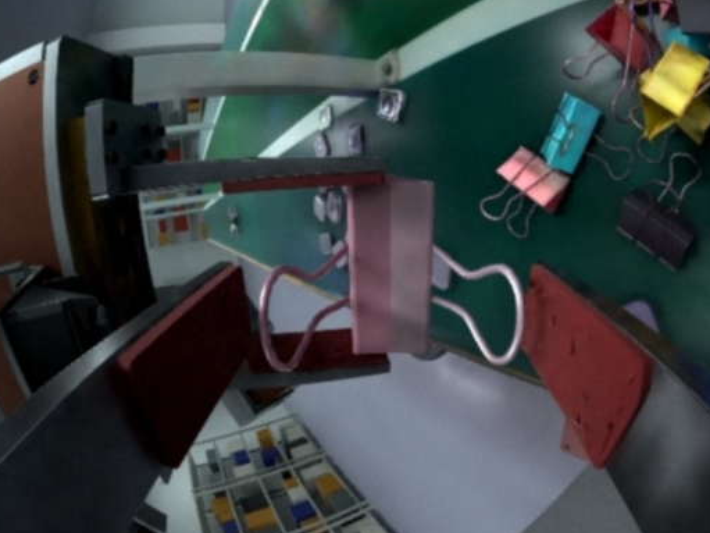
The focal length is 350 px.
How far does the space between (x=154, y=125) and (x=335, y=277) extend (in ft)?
1.80

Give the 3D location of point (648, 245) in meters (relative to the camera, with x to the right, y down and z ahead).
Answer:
(0.189, -0.011, 0.169)

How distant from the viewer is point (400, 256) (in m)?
0.10

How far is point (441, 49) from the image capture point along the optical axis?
30.0cm

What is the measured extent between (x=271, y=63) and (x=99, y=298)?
34.2 centimetres

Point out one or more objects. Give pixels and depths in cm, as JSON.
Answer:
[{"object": "dark red clip", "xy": [606, 29], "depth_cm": 13.0}, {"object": "pink binder clip", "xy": [396, 249], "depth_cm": 9.5}, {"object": "black binder clip", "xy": [657, 219], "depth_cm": 14.9}, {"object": "yellow clip", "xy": [669, 85], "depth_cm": 9.6}]

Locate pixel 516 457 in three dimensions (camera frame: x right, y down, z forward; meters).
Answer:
(0.685, 0.845, 1.252)

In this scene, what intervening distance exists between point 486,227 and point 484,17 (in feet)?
0.66

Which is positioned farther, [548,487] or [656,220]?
[548,487]

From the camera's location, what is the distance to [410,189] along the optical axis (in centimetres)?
8.9

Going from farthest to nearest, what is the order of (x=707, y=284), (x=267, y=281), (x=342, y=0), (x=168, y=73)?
(x=342, y=0) → (x=168, y=73) → (x=707, y=284) → (x=267, y=281)

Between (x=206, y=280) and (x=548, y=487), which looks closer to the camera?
(x=206, y=280)

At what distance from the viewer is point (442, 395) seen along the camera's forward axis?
166.4 cm

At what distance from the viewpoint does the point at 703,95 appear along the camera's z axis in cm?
10.9

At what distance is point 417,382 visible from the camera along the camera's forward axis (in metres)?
1.85

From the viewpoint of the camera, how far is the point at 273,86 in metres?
0.34

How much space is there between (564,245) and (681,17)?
0.612ft

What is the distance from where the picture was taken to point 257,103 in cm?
97.4
